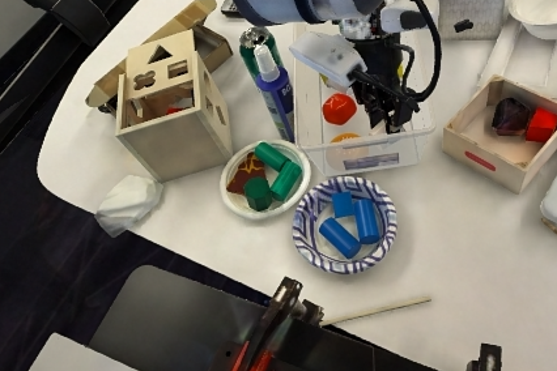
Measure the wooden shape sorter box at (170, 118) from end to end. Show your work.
Physical size ~ 24.9 cm
Edge pixels: (146, 43), (188, 174)
Apparent size = sqrt((188 - 146)**2 + (174 - 43)**2) = 138 px
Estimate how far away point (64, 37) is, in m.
0.100
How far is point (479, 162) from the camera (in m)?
0.663
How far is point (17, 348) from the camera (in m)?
1.521
